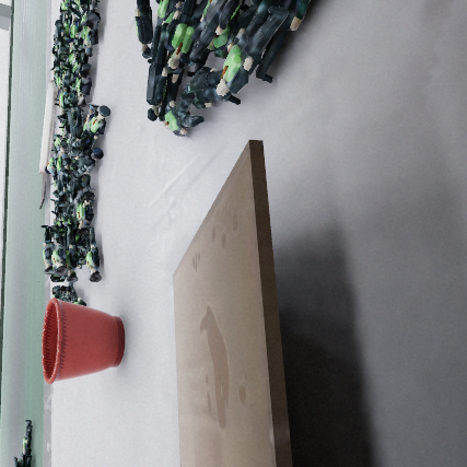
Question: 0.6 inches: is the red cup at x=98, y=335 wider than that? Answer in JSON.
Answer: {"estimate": true}

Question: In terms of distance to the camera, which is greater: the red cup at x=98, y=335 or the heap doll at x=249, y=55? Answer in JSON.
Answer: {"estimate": "red cup"}

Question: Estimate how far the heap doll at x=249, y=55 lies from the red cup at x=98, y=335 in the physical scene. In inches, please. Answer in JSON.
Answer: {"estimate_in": 5.3}

